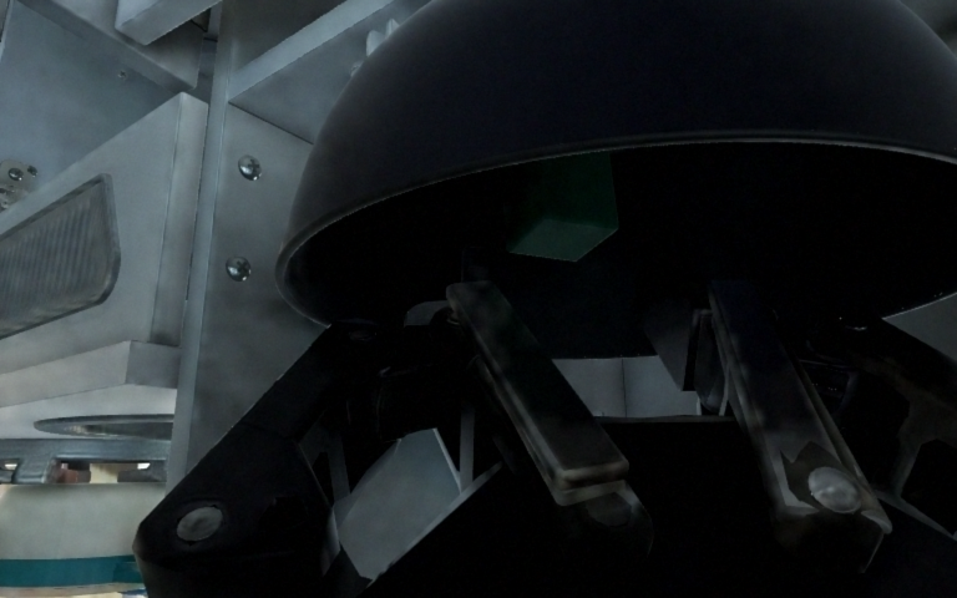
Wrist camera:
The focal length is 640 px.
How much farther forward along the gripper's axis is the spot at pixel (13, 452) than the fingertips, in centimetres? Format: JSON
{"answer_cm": 13.9}
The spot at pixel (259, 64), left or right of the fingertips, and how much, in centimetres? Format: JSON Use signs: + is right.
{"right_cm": -8.3}
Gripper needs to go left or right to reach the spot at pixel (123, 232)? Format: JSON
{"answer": "left"}
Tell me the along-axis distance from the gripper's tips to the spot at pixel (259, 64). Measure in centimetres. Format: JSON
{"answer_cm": 4.4}
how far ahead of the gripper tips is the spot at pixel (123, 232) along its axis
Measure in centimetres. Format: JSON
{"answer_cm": 3.1}
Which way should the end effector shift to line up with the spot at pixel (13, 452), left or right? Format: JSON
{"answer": "left"}
